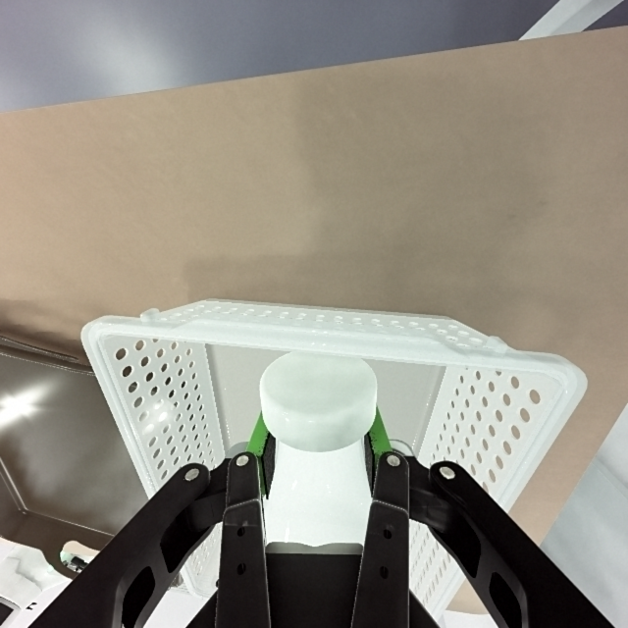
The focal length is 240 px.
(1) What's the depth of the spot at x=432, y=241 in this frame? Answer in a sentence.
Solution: In this image, the depth of the spot at x=432, y=241 is roughly 5.8 inches.
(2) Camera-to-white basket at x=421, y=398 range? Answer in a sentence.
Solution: The white basket at x=421, y=398 has a depth from the camera of 7.6 inches.
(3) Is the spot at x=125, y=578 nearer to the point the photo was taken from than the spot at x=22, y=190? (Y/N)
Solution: Y
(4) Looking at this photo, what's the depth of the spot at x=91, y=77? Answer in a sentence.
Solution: The distance from the camera to the spot at x=91, y=77 comes out to 33.8 inches.
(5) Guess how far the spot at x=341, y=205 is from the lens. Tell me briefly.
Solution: The depth at the spot at x=341, y=205 is 5.7 inches.
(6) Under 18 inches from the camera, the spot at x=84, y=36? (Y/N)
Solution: N
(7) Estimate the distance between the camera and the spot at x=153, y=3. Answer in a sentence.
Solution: The photo places the spot at x=153, y=3 at a depth of 29.9 inches.
